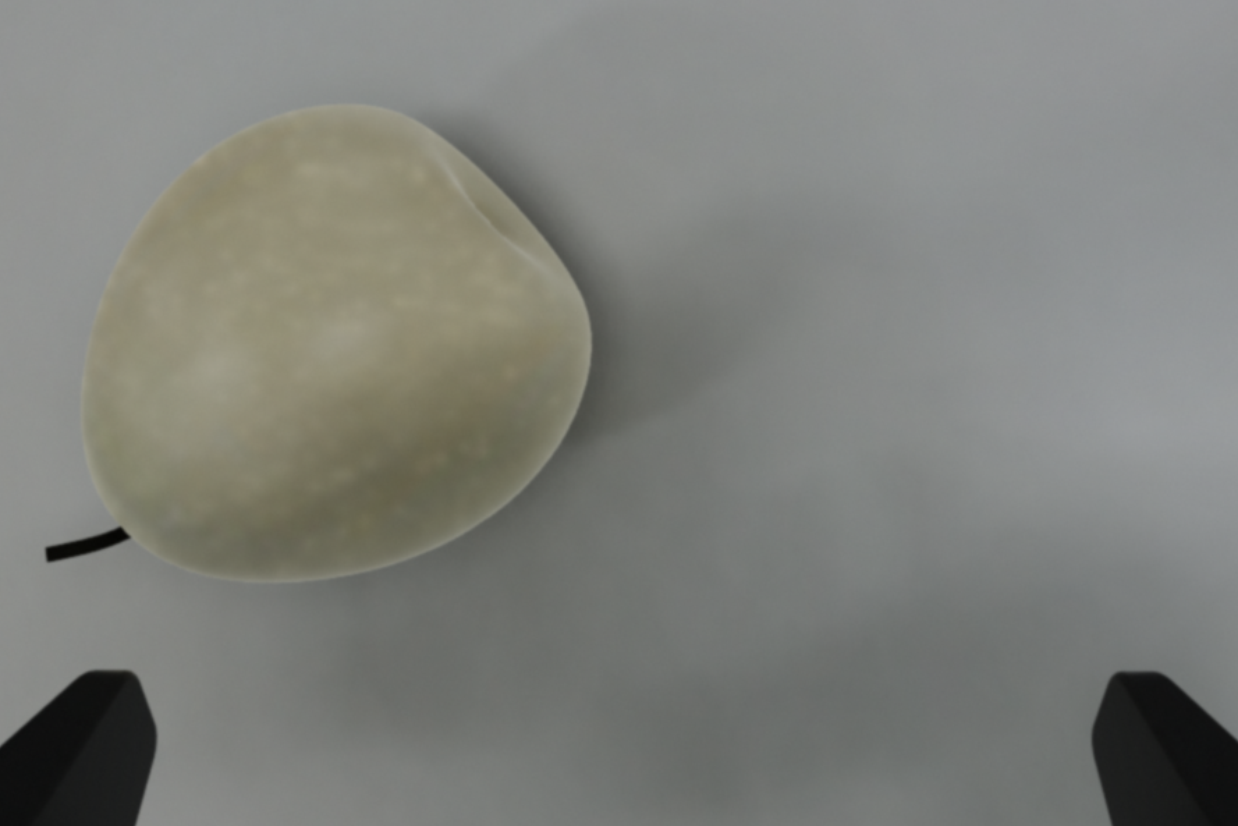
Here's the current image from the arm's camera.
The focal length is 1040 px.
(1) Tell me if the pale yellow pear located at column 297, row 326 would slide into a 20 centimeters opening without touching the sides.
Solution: yes
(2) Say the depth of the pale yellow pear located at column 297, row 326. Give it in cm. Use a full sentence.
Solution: In camera coordinates, the pale yellow pear located at column 297, row 326 has a depth of 13.8 centimeters.
